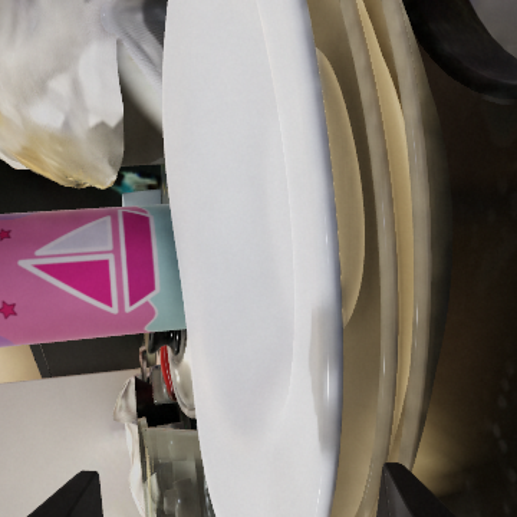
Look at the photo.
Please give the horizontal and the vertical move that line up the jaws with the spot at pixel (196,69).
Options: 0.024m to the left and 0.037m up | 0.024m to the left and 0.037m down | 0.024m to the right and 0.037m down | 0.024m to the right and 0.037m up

0.024m to the left and 0.037m up

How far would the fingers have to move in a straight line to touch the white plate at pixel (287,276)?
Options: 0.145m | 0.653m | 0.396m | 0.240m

0.145m

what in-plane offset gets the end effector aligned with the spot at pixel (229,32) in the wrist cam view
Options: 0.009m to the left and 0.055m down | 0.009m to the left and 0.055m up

0.009m to the left and 0.055m up

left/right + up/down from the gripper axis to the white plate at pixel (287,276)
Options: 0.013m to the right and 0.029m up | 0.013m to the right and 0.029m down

0.013m to the right and 0.029m down

